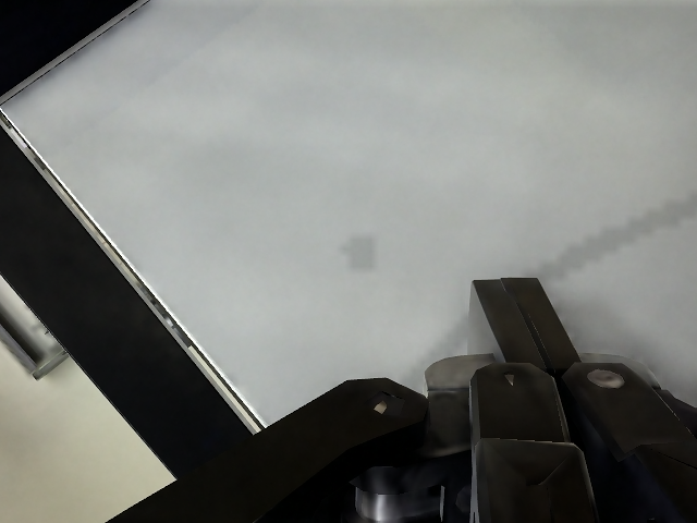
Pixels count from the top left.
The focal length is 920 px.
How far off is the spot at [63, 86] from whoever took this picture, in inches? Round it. Roughly 14 in
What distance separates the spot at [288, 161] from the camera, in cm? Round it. Roughly 25 cm
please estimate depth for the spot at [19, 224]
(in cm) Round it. Roughly 36 cm
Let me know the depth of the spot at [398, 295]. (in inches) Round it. Roughly 8 in
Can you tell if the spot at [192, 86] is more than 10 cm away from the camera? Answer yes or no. Yes
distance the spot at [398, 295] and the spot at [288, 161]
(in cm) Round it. Roughly 7 cm
